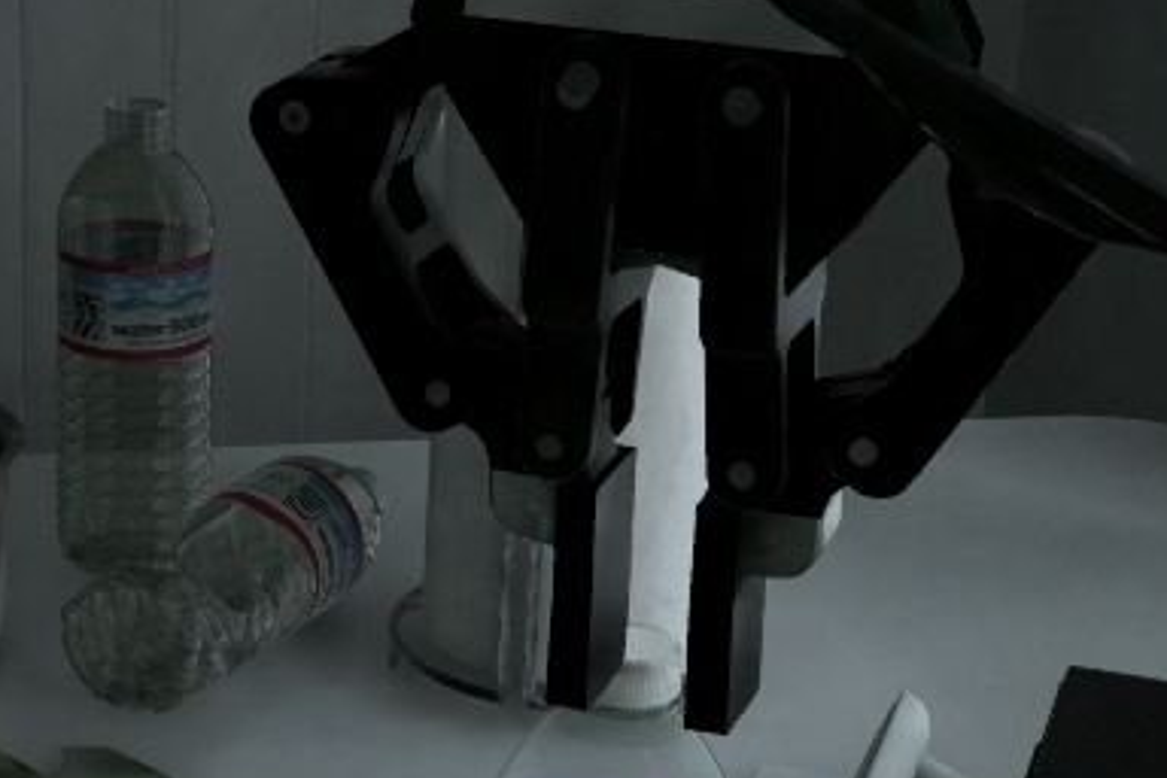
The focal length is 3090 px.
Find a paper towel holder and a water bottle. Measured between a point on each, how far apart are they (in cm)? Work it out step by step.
Paper towel holder: pixel (411, 597), depth ~ 122.2 cm
Water bottle: pixel (120, 442), depth ~ 123.2 cm
Gap across the image ~ 13.2 cm
Depth gap = 123.2 - 122.2 = 1.0 cm
Straight-line distance = sqrt(gap across the image**2 + depth gap**2) = sqrt(13.2**2 + 1.0**2) = 13.2 cm
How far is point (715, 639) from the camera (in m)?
0.473
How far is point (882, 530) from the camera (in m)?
1.358
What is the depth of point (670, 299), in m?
1.106
